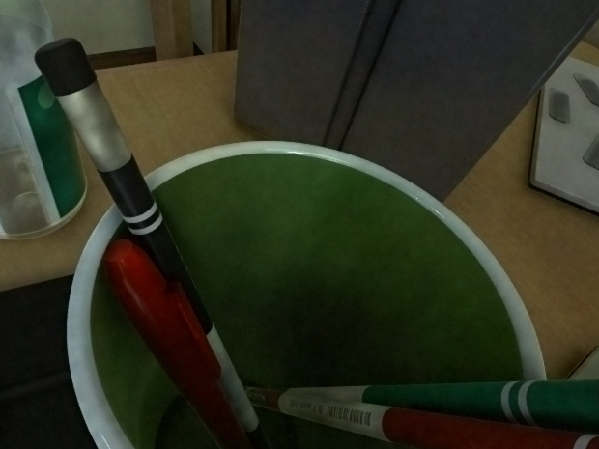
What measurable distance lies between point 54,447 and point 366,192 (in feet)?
0.584

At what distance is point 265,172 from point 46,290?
0.179m

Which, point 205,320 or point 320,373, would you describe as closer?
point 205,320

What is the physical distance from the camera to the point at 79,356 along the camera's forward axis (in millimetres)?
56

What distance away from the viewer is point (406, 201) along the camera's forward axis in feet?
0.336

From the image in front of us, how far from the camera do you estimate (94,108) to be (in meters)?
0.059

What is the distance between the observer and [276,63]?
0.310m

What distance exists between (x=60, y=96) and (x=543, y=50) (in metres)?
0.250

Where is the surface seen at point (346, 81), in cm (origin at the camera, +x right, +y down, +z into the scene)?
(3.0, -9.9, 29.9)

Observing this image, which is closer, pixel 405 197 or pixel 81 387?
pixel 81 387

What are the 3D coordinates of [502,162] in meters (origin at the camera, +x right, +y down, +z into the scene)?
(0.186, -0.057, 0.424)

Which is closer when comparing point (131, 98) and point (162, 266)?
point (162, 266)

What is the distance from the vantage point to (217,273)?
0.435 ft

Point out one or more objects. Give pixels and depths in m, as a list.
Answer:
- red pen [228,435]: 0.121 m

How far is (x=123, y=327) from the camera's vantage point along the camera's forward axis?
0.094 m

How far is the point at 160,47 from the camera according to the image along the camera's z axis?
0.456 m

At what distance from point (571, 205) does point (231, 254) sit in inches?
14.69

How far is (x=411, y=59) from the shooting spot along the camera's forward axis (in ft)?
0.878
